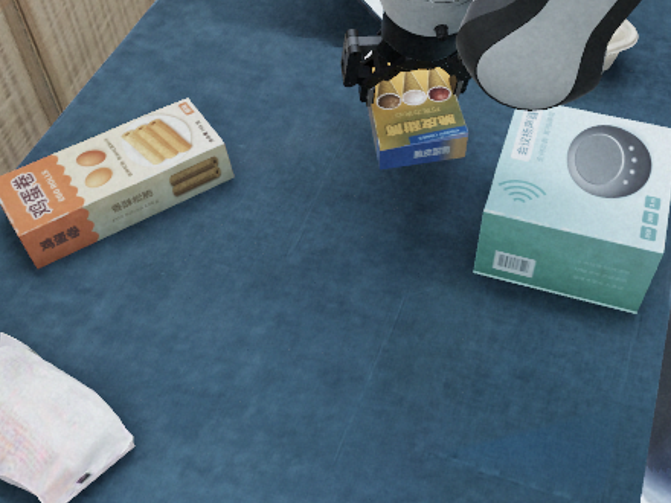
Prompt: What distance is the egg roll box @ (73, 186) from the camera at? Report lengths in m. Round it. Answer in JSON.
Response: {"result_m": 0.84}

Prompt: Is the surface at (629, 5) nearer the camera than the speaker box @ (612, 197), or is it the reverse? Answer in JSON.
Response: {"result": "surface at (629, 5)"}

Prompt: checking depth order, the surface at (529, 29) or the surface at (209, 188) nearer the camera? Answer in JSON.
Response: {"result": "surface at (529, 29)"}

Prompt: Identify whichever of the surface at (642, 267) and the surface at (514, 93) lies farther from the camera. Answer in JSON.
Response: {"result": "surface at (642, 267)"}

Prompt: Need the closer of the surface at (540, 215) and the surface at (470, 16) to the camera. Answer in JSON.
Response: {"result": "surface at (470, 16)"}

Prompt: Please estimate how far the egg roll box @ (73, 186) lies from the speaker box @ (612, 197). Report lengths in m. Round it. Answer in JSON.
Response: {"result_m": 0.52}

